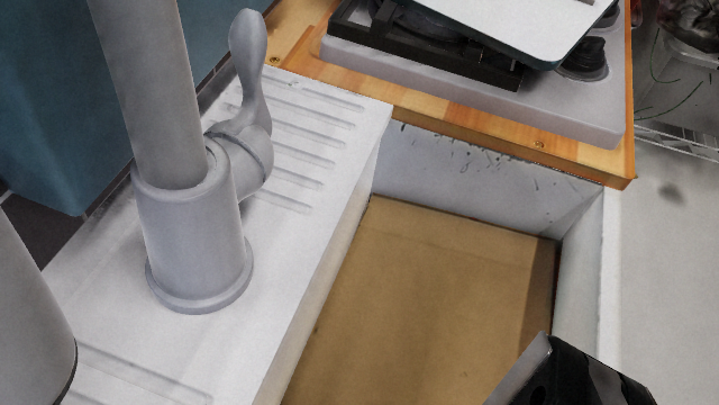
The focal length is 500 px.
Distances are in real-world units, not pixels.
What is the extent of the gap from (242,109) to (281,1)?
212 mm

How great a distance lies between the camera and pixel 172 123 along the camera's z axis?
15.8 cm

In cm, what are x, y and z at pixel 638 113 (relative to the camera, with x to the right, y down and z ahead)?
(60.3, -19.3, 108.9)

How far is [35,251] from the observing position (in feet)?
0.740

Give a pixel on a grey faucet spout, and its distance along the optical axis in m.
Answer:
(144, 38), 0.133 m

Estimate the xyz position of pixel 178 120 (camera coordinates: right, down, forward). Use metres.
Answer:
(-0.057, -0.026, 0.159)

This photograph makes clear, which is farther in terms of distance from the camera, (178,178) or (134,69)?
(178,178)

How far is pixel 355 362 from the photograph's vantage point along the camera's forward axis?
324 mm

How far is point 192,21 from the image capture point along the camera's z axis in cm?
22.3

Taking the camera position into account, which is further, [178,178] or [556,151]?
[556,151]

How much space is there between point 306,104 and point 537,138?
0.509 ft

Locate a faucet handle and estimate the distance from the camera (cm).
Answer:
(254, 129), 22.2 cm

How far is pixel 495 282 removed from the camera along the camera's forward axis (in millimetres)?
362

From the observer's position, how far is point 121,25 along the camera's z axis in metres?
0.129

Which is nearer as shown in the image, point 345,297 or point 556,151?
point 556,151

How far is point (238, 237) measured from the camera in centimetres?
22.0

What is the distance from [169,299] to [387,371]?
0.153 metres

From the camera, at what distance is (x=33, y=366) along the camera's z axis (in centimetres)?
8.0

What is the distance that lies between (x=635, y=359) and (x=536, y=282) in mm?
664
